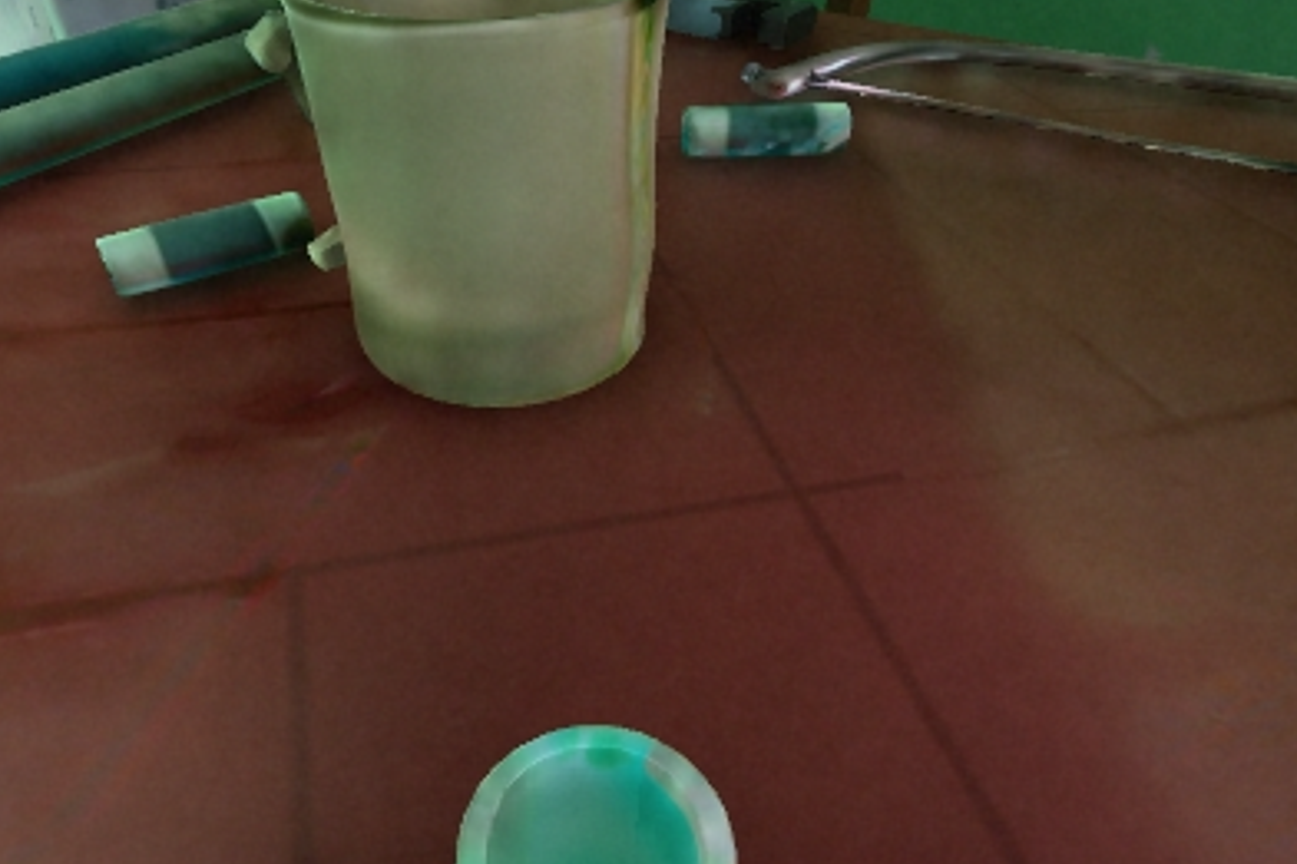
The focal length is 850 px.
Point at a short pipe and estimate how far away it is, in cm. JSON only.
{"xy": [157, 259], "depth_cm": 28.4}
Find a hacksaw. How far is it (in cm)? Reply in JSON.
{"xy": [947, 51], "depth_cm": 47.2}
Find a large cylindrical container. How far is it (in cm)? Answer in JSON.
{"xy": [461, 110], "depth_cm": 19.2}
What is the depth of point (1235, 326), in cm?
28.1
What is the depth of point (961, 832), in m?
0.16
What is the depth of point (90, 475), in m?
0.23
